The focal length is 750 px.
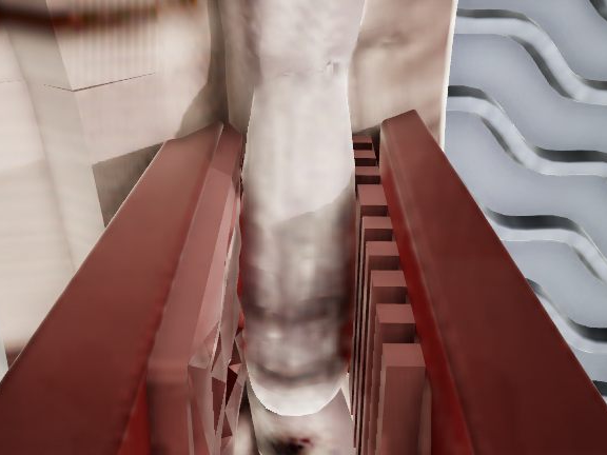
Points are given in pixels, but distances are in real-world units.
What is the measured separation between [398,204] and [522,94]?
0.07 metres

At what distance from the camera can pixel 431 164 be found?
60 mm

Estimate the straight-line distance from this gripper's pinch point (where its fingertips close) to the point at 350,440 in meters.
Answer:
0.03

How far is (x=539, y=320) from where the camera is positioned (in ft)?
0.13

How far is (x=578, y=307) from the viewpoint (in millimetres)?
129

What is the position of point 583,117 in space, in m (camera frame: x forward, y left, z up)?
(0.116, -0.043, 0.017)

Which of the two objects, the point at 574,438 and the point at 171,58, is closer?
the point at 574,438

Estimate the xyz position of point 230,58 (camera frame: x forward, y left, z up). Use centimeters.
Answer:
(6.8, 0.7, 1.5)

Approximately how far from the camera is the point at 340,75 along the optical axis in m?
0.07

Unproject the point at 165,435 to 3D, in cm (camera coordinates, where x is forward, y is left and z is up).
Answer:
(3.8, 0.7, -1.1)

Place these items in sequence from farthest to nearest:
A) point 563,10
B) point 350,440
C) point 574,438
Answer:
point 563,10 > point 350,440 > point 574,438

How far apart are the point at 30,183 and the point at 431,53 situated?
0.133 feet

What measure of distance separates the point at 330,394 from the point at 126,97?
1.21 inches

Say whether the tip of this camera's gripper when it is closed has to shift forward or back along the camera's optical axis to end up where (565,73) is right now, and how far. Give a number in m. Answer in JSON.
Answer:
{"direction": "forward", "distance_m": 0.028}

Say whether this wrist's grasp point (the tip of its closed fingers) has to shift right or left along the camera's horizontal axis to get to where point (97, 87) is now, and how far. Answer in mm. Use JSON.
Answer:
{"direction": "left", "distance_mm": 17}

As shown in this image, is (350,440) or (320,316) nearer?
(320,316)

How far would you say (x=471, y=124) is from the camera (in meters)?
0.11

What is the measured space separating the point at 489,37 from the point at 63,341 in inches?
3.46

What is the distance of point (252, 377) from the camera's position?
64 mm

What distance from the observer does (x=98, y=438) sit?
0.03 m

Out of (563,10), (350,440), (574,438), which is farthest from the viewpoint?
(563,10)

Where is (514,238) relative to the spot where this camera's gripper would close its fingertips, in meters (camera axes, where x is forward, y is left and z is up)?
(0.038, -0.034, -0.004)

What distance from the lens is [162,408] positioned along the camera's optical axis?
3.7cm

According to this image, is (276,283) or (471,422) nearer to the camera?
(471,422)

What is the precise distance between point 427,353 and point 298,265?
0.63 inches

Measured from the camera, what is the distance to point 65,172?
67 mm
